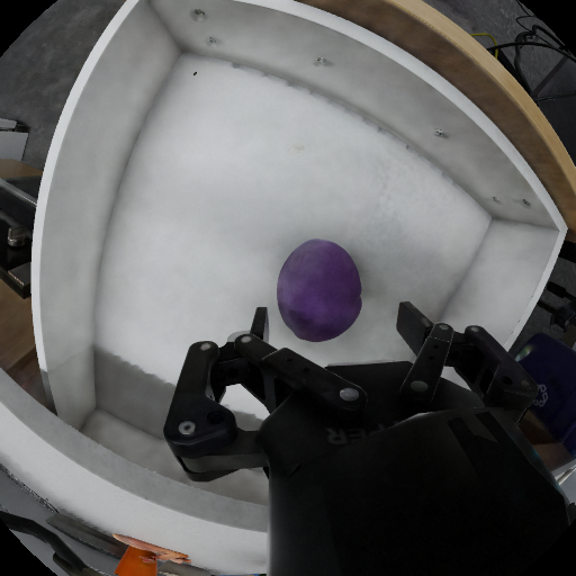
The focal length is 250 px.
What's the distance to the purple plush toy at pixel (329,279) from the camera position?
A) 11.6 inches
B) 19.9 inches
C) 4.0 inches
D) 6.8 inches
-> D) 6.8 inches
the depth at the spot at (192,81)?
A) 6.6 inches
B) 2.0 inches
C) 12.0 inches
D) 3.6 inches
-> A) 6.6 inches
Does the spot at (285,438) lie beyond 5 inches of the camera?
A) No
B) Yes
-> A) No
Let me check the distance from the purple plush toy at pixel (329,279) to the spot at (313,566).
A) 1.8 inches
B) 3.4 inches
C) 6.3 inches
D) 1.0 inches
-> C) 6.3 inches
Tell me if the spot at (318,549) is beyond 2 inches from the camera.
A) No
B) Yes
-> A) No
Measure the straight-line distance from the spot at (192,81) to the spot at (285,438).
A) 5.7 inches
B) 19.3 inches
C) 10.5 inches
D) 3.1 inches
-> C) 10.5 inches
